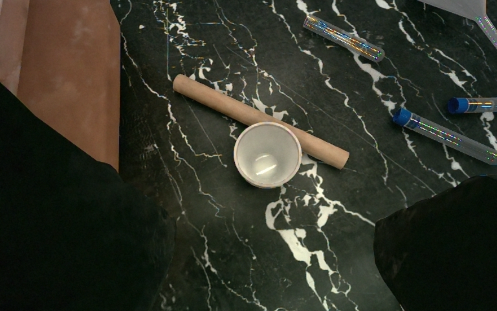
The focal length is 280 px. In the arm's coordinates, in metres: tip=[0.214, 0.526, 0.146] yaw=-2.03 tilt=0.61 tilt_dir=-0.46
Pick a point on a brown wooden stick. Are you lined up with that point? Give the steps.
Brown wooden stick: pixel (192, 92)
Where the gripper would land if lowered straight down: (259, 226)
Offset right in the picture ≈ -0.053 m
Offset up in the picture ≈ 0.104 m
Picture right, in the arm's axes = (cos(yaw), sin(yaw)) = (cos(-2.03), sin(-2.03)) = (-0.443, -0.896)
Picture up, in the arm's axes = (-sin(yaw), cos(yaw)) = (0.896, -0.443)
Move = offset right · picture right + offset up · picture up = -0.053 · (-0.443, -0.896) + 0.104 · (0.896, -0.443) = (0.117, 0.001) m
New position = tip + move = (0.214, 0.526) + (0.117, 0.001) = (0.331, 0.527) m
Distance to move = √(0.117² + 0.001²) = 0.117 m
Lined up (within 0.02 m)? 0.117 ≥ 0.02, so no
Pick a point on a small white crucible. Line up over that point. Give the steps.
Small white crucible: pixel (276, 158)
Where the gripper would land if lowered straight down: (259, 226)
Offset right in the picture ≈ 0.015 m
Offset up in the picture ≈ 0.052 m
Picture right, in the arm's axes = (cos(yaw), sin(yaw)) = (cos(-2.03), sin(-2.03)) = (-0.443, -0.896)
Picture up, in the arm's axes = (-sin(yaw), cos(yaw)) = (0.896, -0.443)
Move = offset right · picture right + offset up · picture up = 0.015 · (-0.443, -0.896) + 0.052 · (0.896, -0.443) = (0.040, -0.036) m
New position = tip + move = (0.214, 0.526) + (0.040, -0.036) = (0.254, 0.490) m
Distance to move = √(0.040² + (-0.036)²) = 0.054 m
Lined up before the move (within 0.02 m)? 0.054 ≥ 0.02, so no
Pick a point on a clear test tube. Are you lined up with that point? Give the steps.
Clear test tube: pixel (373, 53)
Where the gripper would land if lowered straight down: (259, 226)
Offset right in the picture ≈ 0.100 m
Offset up in the picture ≈ 0.143 m
Picture right, in the arm's axes = (cos(yaw), sin(yaw)) = (cos(-2.03), sin(-2.03)) = (-0.443, -0.896)
Picture up, in the arm's axes = (-sin(yaw), cos(yaw)) = (0.896, -0.443)
Move = offset right · picture right + offset up · picture up = 0.100 · (-0.443, -0.896) + 0.143 · (0.896, -0.443) = (0.084, -0.153) m
New position = tip + move = (0.214, 0.526) + (0.084, -0.153) = (0.298, 0.373) m
Distance to move = √(0.084² + (-0.153)²) = 0.175 m
Lined up (within 0.02 m)? 0.175 ≥ 0.02, so no
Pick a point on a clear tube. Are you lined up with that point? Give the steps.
Clear tube: pixel (468, 146)
Where the gripper would land if lowered straight down: (259, 226)
Offset right in the picture ≈ 0.162 m
Offset up in the picture ≈ 0.059 m
Picture right, in the arm's axes = (cos(yaw), sin(yaw)) = (cos(-2.03), sin(-2.03)) = (-0.443, -0.896)
Picture up, in the arm's axes = (-sin(yaw), cos(yaw)) = (0.896, -0.443)
Move = offset right · picture right + offset up · picture up = 0.162 · (-0.443, -0.896) + 0.059 · (0.896, -0.443) = (-0.019, -0.171) m
New position = tip + move = (0.214, 0.526) + (-0.019, -0.171) = (0.195, 0.355) m
Distance to move = √((-0.019)² + (-0.171)²) = 0.172 m
Lined up (within 0.02 m)? 0.172 ≥ 0.02, so no
